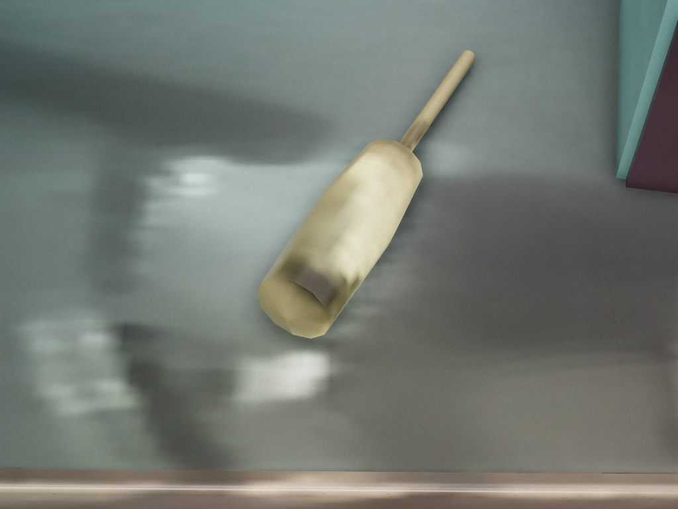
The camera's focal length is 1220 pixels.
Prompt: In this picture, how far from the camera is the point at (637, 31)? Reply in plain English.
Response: The camera is separated from the point at (637, 31) by 299 mm.

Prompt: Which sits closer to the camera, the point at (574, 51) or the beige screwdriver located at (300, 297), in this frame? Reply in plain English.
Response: When the point at (574, 51) and the beige screwdriver located at (300, 297) are compared by distance to the camera, the closer is the beige screwdriver located at (300, 297).

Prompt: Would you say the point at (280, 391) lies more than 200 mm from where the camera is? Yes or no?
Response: yes

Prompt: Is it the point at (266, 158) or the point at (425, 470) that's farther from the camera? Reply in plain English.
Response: From the camera's viewpoint, the farther of the point at (266, 158) and the point at (425, 470) is the point at (266, 158).

